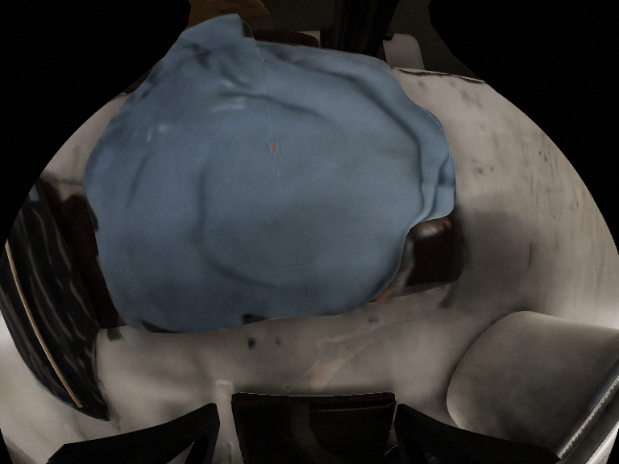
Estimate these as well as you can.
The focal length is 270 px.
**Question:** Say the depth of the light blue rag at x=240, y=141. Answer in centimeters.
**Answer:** Around 8.6 centimeters.

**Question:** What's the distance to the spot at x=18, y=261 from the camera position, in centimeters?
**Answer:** That's 10.1 centimeters.

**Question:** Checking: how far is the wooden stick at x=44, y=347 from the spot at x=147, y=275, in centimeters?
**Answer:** Around 11.9 centimeters.

